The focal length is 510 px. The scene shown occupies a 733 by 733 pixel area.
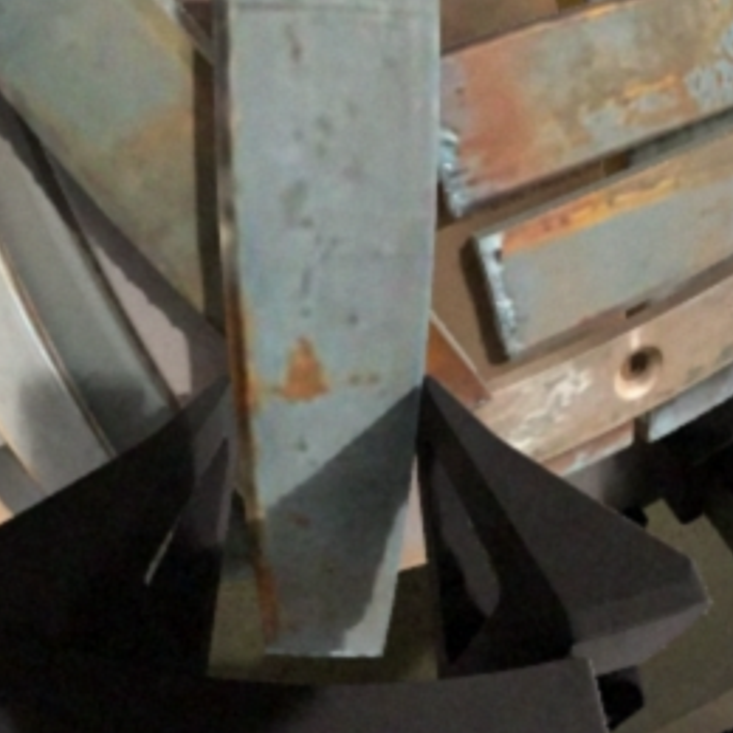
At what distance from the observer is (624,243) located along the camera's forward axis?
0.447ft

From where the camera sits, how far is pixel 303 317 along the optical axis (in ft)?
0.336

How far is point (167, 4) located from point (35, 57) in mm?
35

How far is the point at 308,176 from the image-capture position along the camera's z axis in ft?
0.290

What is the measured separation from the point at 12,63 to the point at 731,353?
253 mm

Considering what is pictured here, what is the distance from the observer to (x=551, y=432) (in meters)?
0.171

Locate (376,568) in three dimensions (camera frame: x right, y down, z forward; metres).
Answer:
(0.004, 0.060, 0.144)

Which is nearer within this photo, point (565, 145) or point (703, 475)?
point (565, 145)

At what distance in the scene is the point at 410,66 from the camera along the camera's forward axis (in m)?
0.079

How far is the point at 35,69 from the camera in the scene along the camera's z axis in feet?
0.269

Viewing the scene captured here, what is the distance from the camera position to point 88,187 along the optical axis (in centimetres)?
9.9

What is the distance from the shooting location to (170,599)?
0.090m

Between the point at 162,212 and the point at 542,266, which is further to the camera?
the point at 542,266

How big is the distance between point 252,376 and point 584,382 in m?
0.111

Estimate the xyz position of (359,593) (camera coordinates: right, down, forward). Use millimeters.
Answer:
(-1, 72, 150)

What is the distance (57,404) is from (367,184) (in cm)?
12.7

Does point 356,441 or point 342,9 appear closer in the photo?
point 342,9

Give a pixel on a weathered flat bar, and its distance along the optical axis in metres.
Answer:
(342, 18), 0.074 metres

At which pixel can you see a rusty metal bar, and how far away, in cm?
(506, 142), 11.7 cm
